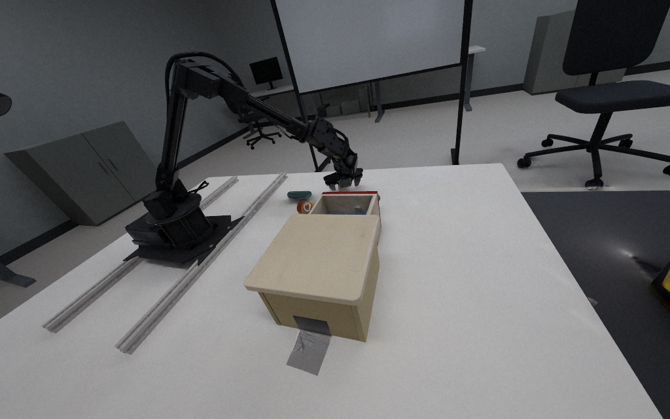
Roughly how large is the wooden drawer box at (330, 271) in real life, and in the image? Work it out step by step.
Physical size: about 17.4 cm
Endpoints: (259, 259), (377, 280)
Size in pixels = sqrt((377 - 259)^2 + (280 - 259)^2) = 120 px
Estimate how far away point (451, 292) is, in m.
0.337
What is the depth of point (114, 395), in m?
0.314
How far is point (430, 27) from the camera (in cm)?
151.1
